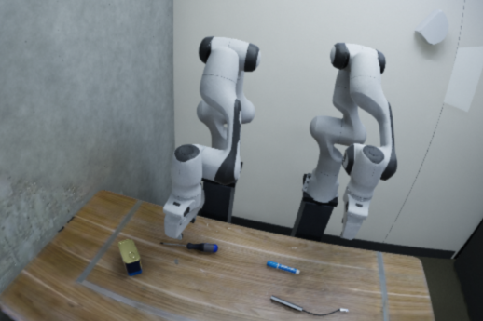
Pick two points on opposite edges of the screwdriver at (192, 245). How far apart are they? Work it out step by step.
Actual size ≈ 21.3 cm
Opposite edges: (160, 243), (218, 248)
Size in pixels = √((218 − 160)² + (248 − 243)²) = 58 px
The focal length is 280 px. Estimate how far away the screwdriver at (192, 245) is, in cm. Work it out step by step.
Distance from the camera = focal length × actual size ÷ size in pixels = 280 × 21.3 ÷ 58 = 102.8 cm
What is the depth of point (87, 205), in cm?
116.9
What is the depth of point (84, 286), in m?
0.810
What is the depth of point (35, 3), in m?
0.709
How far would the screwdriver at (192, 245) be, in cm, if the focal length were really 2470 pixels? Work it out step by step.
Distance from the camera = focal length × actual size ÷ size in pixels = 2470 × 21.3 ÷ 58 = 907.1 cm
